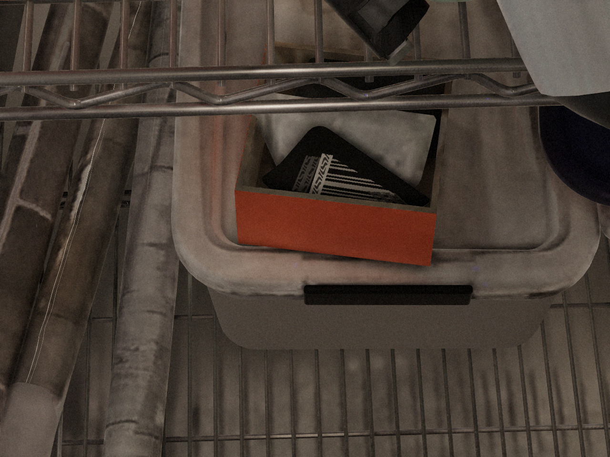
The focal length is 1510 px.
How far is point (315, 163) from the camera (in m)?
0.995
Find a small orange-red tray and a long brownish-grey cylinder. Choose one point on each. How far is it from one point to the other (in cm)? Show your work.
Small orange-red tray: pixel (309, 217), depth ≈ 98.9 cm
Long brownish-grey cylinder: pixel (38, 383), depth ≈ 113.7 cm
Offset in the image plane ≈ 23.8 cm
Depth offset = 113.7 − 98.9 = 14.8 cm
Straight-line distance = √(offset in the image plane² + depth offset²) = √(23.8² + 14.8²) = 28.0 cm
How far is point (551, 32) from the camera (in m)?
0.267
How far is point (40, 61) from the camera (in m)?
1.249
